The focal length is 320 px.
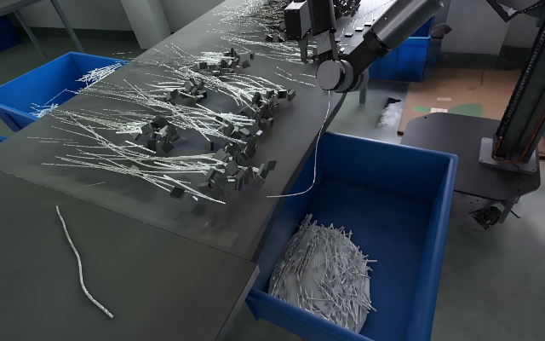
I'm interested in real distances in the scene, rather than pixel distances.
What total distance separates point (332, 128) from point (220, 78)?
3.686 feet

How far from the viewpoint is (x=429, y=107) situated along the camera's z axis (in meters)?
2.151

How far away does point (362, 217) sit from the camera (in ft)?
3.129

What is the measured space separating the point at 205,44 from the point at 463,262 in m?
1.482

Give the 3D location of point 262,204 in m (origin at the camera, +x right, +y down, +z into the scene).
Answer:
(-0.022, 0.075, 0.716)

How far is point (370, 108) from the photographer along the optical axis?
225.8cm

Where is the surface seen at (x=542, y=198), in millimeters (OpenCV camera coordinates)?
(1292, 132, 1529)

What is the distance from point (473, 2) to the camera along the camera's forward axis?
84.72 inches

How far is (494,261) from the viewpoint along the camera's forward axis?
4.387ft

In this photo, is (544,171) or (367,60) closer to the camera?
(367,60)

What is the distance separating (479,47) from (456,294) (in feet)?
6.219

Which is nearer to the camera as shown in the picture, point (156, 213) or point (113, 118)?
point (156, 213)

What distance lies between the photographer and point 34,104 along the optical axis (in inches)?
64.13

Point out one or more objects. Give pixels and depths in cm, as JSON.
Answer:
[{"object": "loose white tubes", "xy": [335, 291], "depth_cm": 77.3}]

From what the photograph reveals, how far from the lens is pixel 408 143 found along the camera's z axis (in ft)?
4.790

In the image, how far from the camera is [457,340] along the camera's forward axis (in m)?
1.145

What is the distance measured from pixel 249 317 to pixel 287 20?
1107mm

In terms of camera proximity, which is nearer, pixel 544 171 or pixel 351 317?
pixel 351 317
